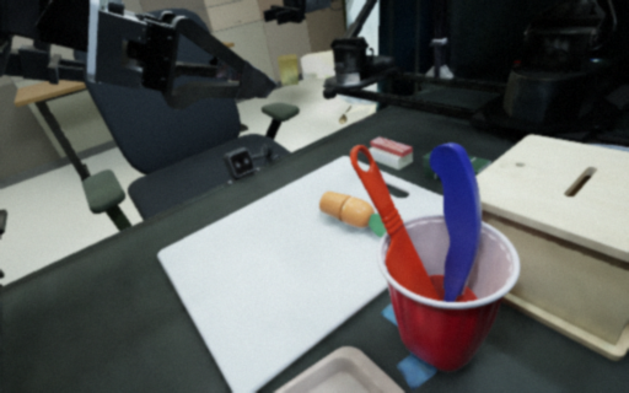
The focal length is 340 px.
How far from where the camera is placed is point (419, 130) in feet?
2.316

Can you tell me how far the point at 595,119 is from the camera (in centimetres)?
55.9

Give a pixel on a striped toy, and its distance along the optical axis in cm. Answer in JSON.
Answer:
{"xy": [404, 150], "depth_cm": 57.2}

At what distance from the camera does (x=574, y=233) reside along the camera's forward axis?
0.840 feet

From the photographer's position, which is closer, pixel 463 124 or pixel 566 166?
pixel 566 166

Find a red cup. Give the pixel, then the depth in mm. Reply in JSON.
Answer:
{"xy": [453, 326], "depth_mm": 240}

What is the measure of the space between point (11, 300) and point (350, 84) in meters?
0.861

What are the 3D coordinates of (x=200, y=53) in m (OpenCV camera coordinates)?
(-0.392, -0.494, 1.189)

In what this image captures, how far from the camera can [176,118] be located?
3.903 feet

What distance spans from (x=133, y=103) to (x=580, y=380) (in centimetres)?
123.5

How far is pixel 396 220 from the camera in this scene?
284mm

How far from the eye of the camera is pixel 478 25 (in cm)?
79.2

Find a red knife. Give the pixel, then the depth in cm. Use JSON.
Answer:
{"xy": [406, 256], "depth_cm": 28.5}

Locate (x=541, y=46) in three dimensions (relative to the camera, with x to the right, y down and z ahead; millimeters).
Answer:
(375, -249, 569)

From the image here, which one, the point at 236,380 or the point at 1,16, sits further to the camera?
the point at 236,380

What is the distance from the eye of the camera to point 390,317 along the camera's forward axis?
1.141 feet

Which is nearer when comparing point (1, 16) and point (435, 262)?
point (1, 16)

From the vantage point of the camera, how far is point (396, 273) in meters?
0.275

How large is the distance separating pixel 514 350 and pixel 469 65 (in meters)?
0.748

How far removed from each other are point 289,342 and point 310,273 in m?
0.091
